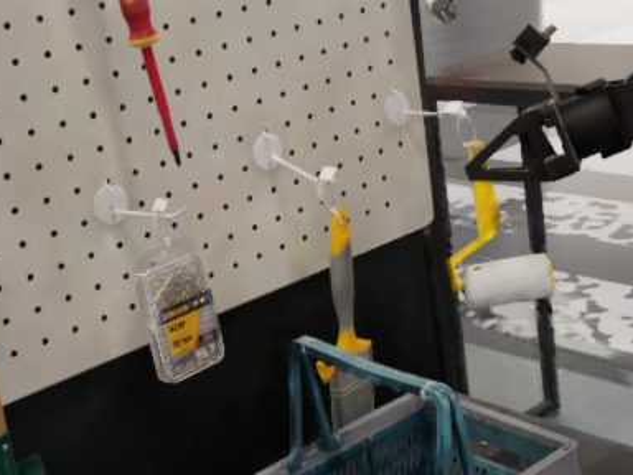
1. Can you tell how far the blue basket at pixel 556,449 is from the camera? Say it as you would aloud.
One hundred one centimetres.
2. So how far away from us is the surface at 9,193 in this picture? Say it as you would aloud.
Ninety-four centimetres.
3. Guess how far the yellow handled paint roller at pixel 478,292 is from the lens. Say it as you would aloud.
One hundred eleven centimetres.
4. Estimate the camera's range to the clear plastic pack at pixel 187,309. Say it as you would aloud.
Ninety-eight centimetres.
